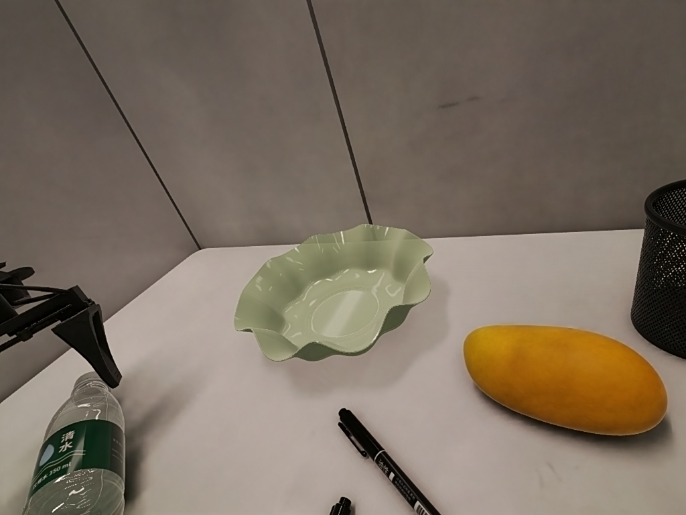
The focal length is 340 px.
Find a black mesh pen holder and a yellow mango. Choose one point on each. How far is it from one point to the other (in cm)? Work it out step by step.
Black mesh pen holder: pixel (667, 316), depth: about 23.7 cm
Yellow mango: pixel (577, 384), depth: about 20.4 cm
Gap across the image: about 9.2 cm
Depth gap = 23.7 - 20.4 = 3.3 cm
Straight-line distance = sqrt(gap across the image^2 + depth gap^2) = sqrt(9.2^2 + 3.3^2) = 9.8 cm
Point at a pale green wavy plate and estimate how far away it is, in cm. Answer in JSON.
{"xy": [305, 312], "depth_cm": 41.1}
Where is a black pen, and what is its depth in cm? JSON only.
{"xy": [381, 457], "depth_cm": 23.5}
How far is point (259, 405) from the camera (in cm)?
31.9
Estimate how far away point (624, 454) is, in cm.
20.6
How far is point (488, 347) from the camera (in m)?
0.249
